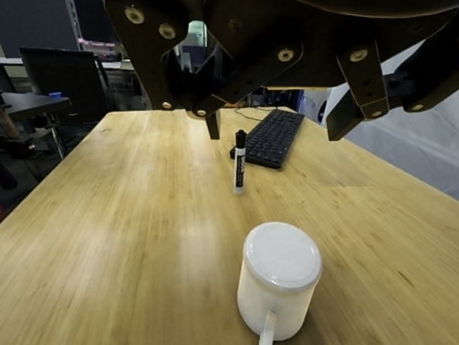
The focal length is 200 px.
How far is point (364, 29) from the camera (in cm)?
6.6
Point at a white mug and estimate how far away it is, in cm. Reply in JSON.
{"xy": [286, 276], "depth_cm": 15.0}
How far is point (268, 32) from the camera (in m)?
0.068
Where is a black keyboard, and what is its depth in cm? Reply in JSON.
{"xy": [278, 142], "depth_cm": 52.6}
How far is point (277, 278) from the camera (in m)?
0.147
